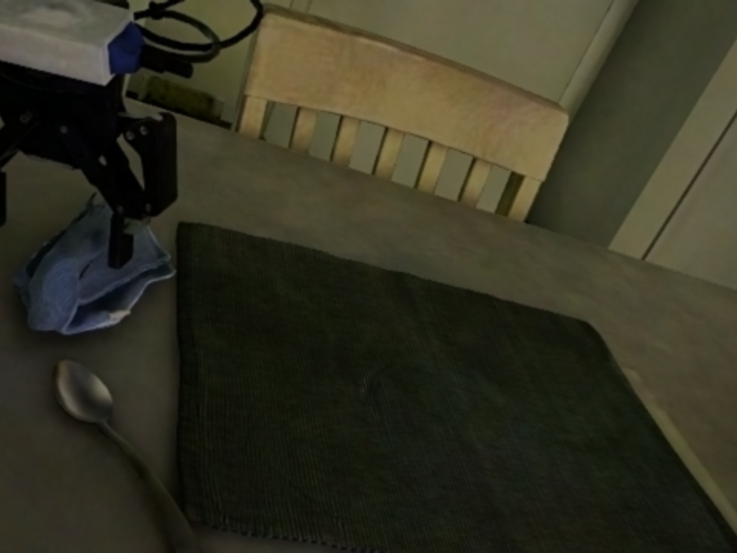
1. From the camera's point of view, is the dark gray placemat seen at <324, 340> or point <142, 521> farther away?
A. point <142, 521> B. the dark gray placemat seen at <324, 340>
B
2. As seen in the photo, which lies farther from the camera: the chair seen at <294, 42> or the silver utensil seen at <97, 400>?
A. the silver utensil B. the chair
B
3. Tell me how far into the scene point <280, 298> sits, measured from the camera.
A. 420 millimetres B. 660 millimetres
B
